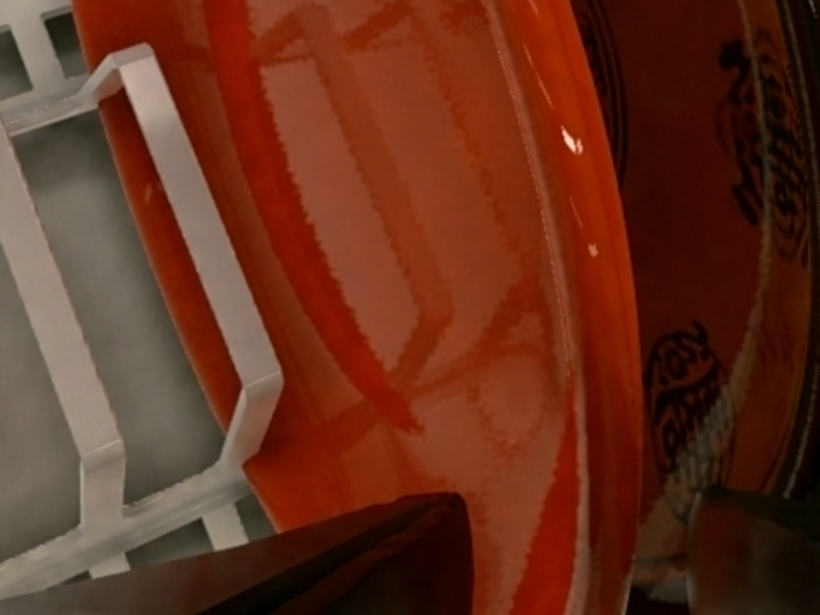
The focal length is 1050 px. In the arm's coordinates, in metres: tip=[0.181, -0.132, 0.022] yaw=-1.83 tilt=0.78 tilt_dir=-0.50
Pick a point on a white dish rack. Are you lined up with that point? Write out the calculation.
White dish rack: pixel (38, 274)
Where the gripper would land, going straight down: (463, 454)
Error right in the picture ≈ -0.059 m
Error up in the picture ≈ 0.025 m
Picture right, in the arm's axes = (cos(yaw), sin(yaw)) = (cos(-1.83), sin(-1.83)) = (-0.256, -0.967)
Picture up, in the arm's axes = (-sin(yaw), cos(yaw)) = (0.967, -0.256)
Move = error right × picture right + error up × picture up = -0.059 × (-0.256, -0.967) + 0.025 × (0.967, -0.256) = (0.039, 0.051) m
Target = tip + move = (0.181, -0.132) + (0.039, 0.051) = (0.220, -0.081) m
Distance to move = √(0.039² + 0.051²) = 0.064 m
Lined up (within 0.02 m)? 0.064 ≥ 0.02, so no
